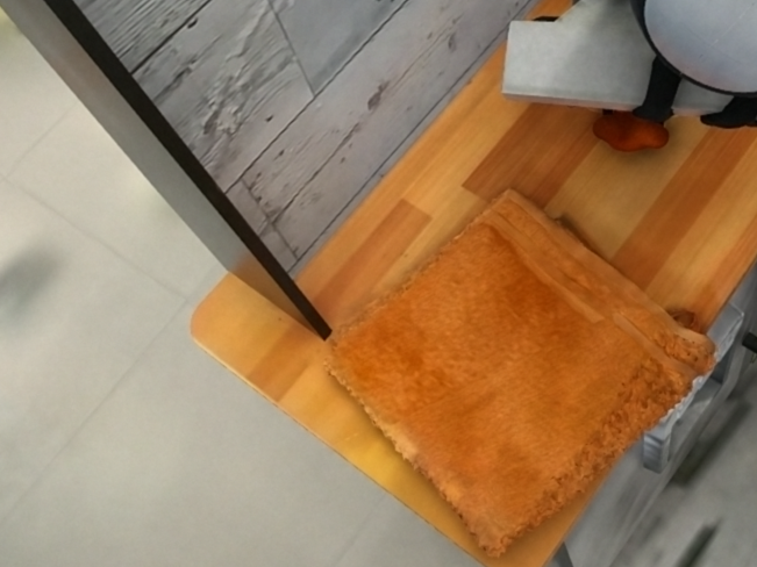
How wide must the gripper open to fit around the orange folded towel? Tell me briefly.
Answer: Approximately 0.176 m.
